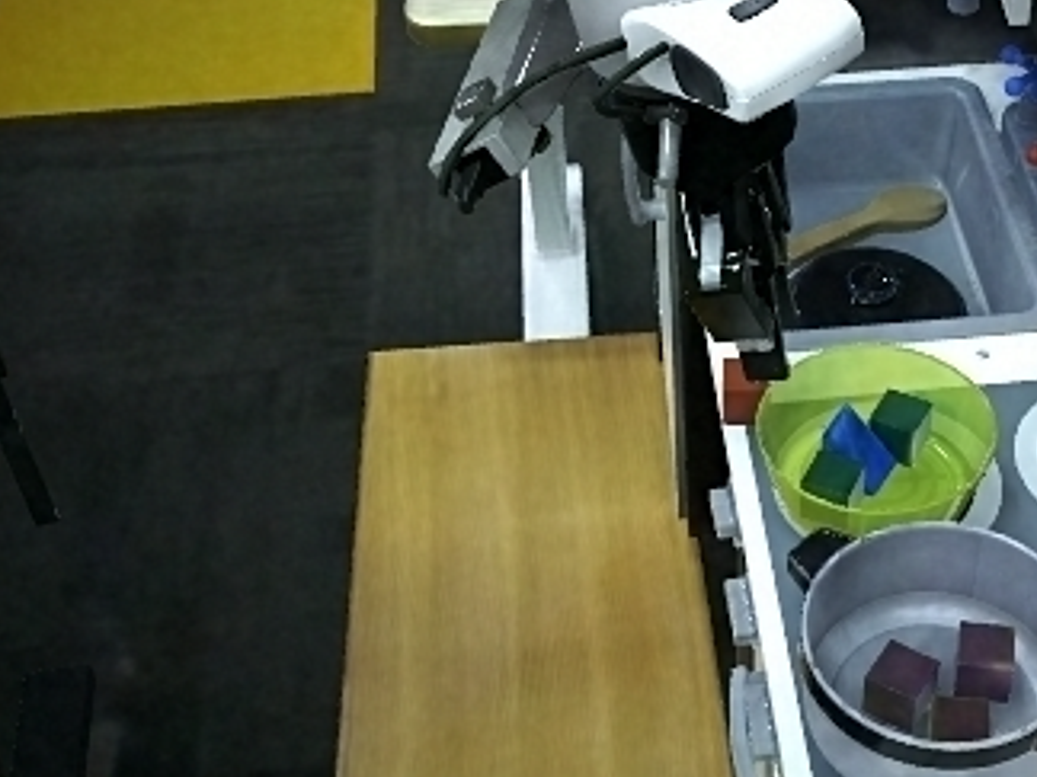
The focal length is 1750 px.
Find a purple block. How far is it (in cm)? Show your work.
Location: (891, 676)
Endpoints: (882, 719), (916, 652)
Span in pixels = sqrt((916 - 882)^2 + (719 - 652)^2) = 75 px
True span ≈ 3.4 cm
Distance from the camera = focal length * true span / span in pixels = 1750 * 3.4 / 75 = 79.3 cm
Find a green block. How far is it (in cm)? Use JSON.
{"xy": [891, 417], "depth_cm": 89.0}
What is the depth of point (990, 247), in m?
1.087
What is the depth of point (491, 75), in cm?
74.5
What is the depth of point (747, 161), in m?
0.744
